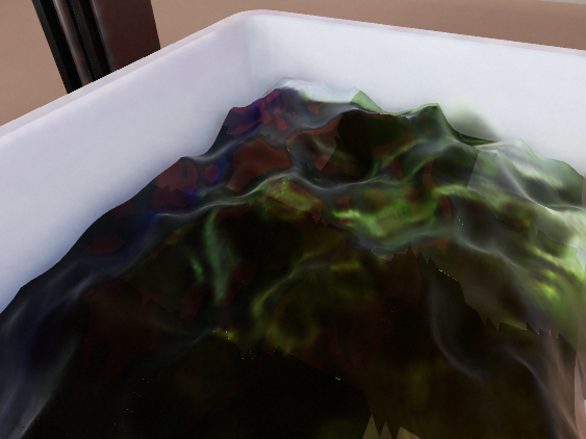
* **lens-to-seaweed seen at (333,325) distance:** 13.2 cm.
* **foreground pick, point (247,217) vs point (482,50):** Point (247,217).
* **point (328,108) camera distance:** 23.7 cm.
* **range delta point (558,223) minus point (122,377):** 5.8 cm.
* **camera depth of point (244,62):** 25.1 cm.
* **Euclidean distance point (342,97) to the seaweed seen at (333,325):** 15.4 cm.
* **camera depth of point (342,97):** 24.4 cm.
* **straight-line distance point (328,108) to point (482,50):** 8.2 cm.
